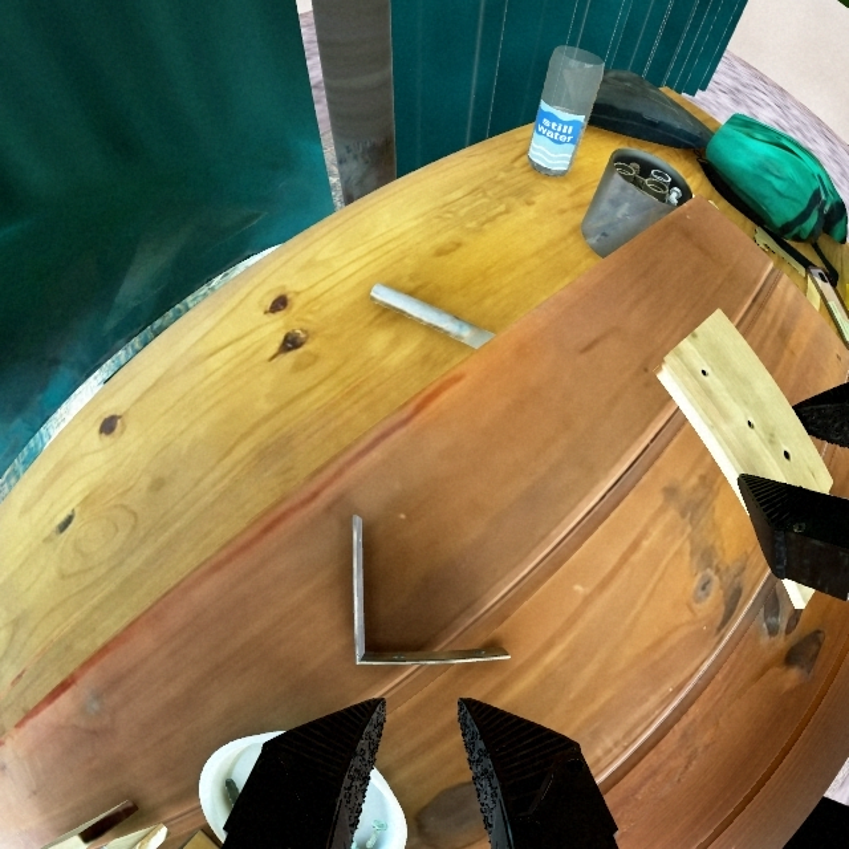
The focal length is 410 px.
depth reading for the metal angle bracket at 360,645 (centimeters):
15.8
the light wooden block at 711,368 sideways correction (centimeters; use signs: + is right):
13.9
fingertip-nearest of the point at 373,823, the silvery metal bar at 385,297:
point at 373,823
TCP lateral offset to the drilled wooden board at 723,460 (centimeters; positive means right):
14.3
the light wooden block approach-axis distance ahead of gripper (centimeters):
3.0
forward distance from fingertips along the gripper's axis to the drilled wooden board at 723,460 (centimeters):
2.9
the metal angle bracket at 360,645 lateral side relative to the gripper:
left
lateral gap from the gripper to the point at 411,658 (centimeters; use signs: + is right):
-0.4
